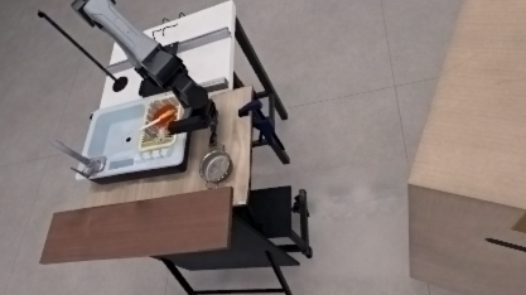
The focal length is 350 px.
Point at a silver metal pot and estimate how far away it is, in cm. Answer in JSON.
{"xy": [215, 170], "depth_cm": 100.8}
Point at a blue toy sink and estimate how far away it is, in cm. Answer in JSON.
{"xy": [117, 138], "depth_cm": 119.3}
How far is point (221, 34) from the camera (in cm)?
122.2
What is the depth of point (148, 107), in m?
1.097
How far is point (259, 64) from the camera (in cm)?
155.7
